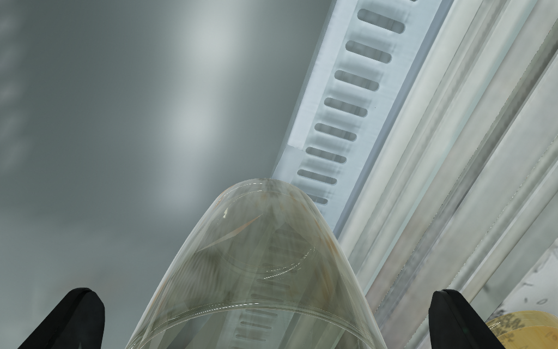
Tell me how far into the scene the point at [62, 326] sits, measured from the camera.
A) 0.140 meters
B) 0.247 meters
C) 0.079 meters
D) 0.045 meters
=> C)
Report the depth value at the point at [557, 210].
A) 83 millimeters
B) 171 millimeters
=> B)
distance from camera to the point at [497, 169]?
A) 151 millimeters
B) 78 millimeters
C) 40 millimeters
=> A)
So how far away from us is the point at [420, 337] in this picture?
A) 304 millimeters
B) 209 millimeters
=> B)
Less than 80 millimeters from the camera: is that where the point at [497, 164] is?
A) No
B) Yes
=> A)
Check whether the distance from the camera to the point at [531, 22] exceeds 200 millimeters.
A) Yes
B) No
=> B)
